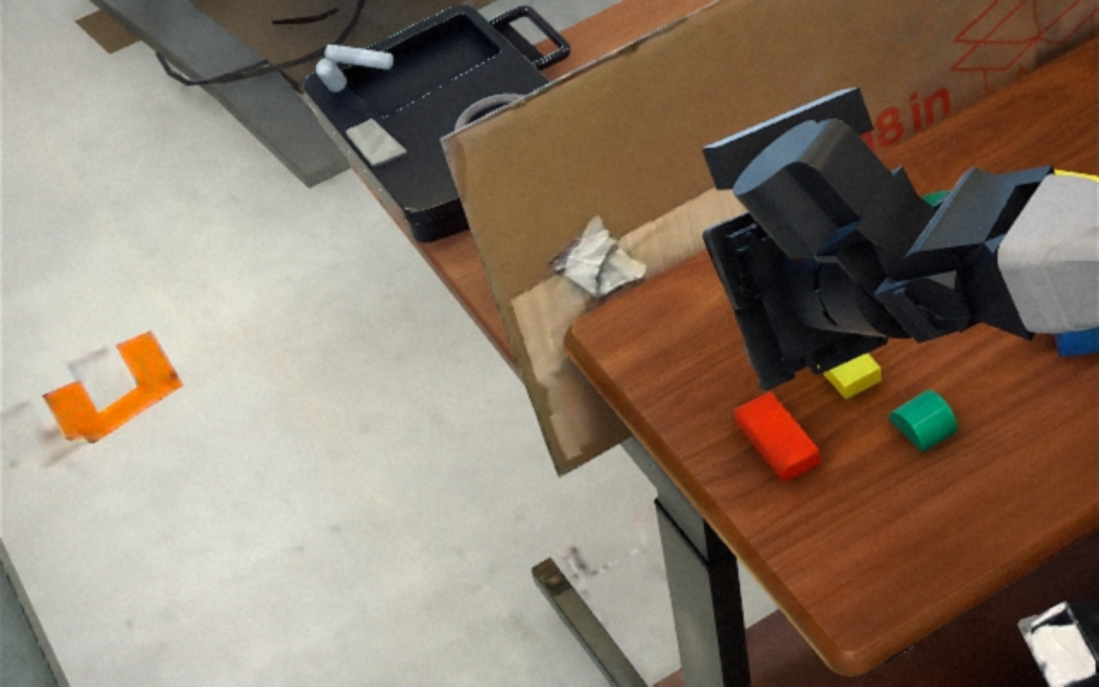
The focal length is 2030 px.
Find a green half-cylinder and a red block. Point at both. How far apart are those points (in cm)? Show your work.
Green half-cylinder: pixel (922, 426), depth ≈ 131.5 cm
Red block: pixel (777, 425), depth ≈ 133.4 cm
Offset across the image ≈ 9.2 cm
Depth offset = 133.4 - 131.5 = 1.9 cm
Straight-line distance = sqrt(offset across the image^2 + depth offset^2) = sqrt(9.2^2 + 1.9^2) = 9.4 cm
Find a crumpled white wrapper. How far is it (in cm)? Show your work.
Pixel: (591, 267)
Edge pixels: (575, 239), (620, 284)
Span in pixels = sqrt((620 - 575)^2 + (284 - 239)^2) = 64 px
Physical span ≈ 4.8 cm
Depth = focal length * physical span / span in pixels = 2030 * 4.8 / 64 = 152.2 cm
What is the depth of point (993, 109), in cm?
151.8
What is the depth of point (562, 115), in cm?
138.4
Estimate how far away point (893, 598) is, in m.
1.25
